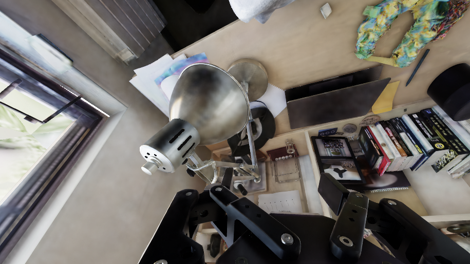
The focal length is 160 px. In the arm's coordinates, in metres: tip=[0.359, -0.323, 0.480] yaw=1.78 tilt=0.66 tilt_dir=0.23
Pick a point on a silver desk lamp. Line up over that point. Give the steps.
Silver desk lamp: at (207, 99)
Spot straight below the gripper: (261, 12)
Offset right in the picture ≈ -0.089 m
Offset up in the picture ≈ 0.000 m
Picture right, in the arm's axes = (cos(yaw), sin(yaw)) = (cos(1.78), sin(1.78)) = (-0.208, 0.978)
Picture up, in the arm's axes = (-sin(yaw), cos(yaw)) = (-0.978, -0.208)
Move = offset right × picture right + offset up × picture up = -0.089 × (-0.208, 0.978) + 0.000 × (-0.978, -0.208) = (0.019, -0.087) m
Target = tip + move = (0.359, -0.323) + (0.019, -0.087) = (0.378, -0.410) m
Distance to move = √(0.019² + (-0.087)²) = 0.089 m
Already lined up (within 0.02 m)? 0.089 ≥ 0.02, so no
